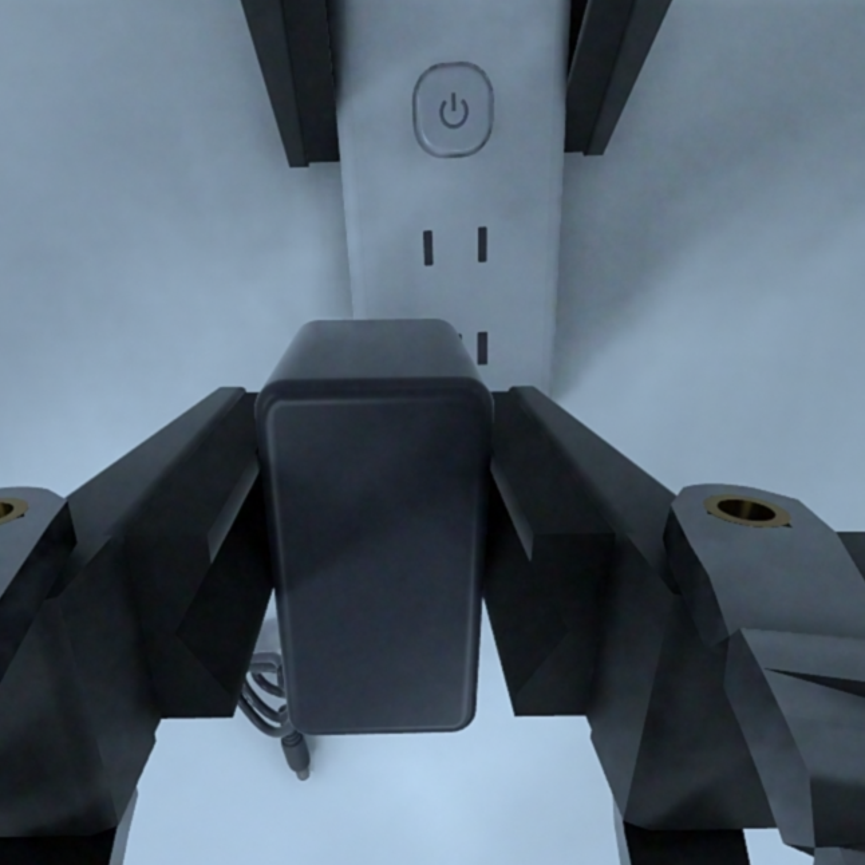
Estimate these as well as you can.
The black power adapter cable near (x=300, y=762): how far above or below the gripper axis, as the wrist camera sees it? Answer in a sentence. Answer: The TCP, moving up or down in the tool frame to center on the black power adapter cable near (x=300, y=762), needs to go 6.0in down.
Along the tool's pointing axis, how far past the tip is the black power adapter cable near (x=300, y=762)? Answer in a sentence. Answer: Depth-wise, along the approach, the black power adapter cable near (x=300, y=762) lies in front of the fingers by 3.0in.
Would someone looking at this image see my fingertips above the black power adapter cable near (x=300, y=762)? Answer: Yes.
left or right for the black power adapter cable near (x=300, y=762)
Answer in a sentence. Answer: In this image, the black power adapter cable near (x=300, y=762) sits on the gripper's left.
